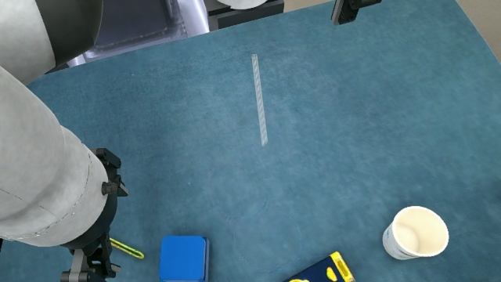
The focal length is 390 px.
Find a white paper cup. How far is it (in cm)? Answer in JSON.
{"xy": [406, 230], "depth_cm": 59.9}
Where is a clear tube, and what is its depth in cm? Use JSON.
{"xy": [263, 123], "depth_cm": 66.7}
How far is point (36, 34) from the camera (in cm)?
26.2
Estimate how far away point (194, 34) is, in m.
1.197
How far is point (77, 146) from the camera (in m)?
0.287
